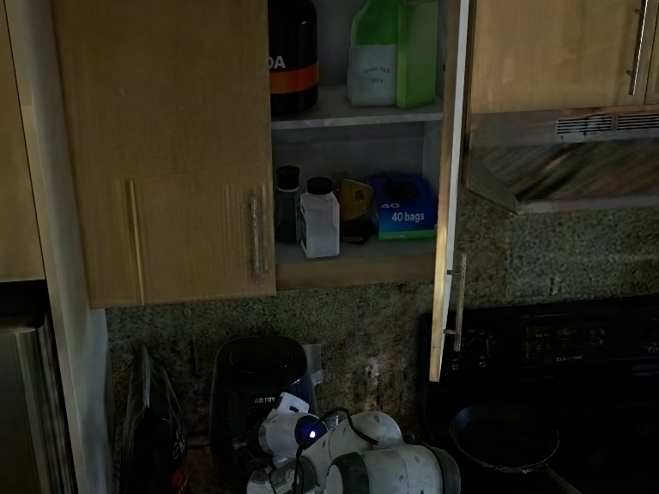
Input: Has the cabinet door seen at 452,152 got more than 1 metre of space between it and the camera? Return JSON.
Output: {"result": true}
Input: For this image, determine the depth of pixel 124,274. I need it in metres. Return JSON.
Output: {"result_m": 2.12}
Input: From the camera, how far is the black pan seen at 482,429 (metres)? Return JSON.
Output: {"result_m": 2.60}
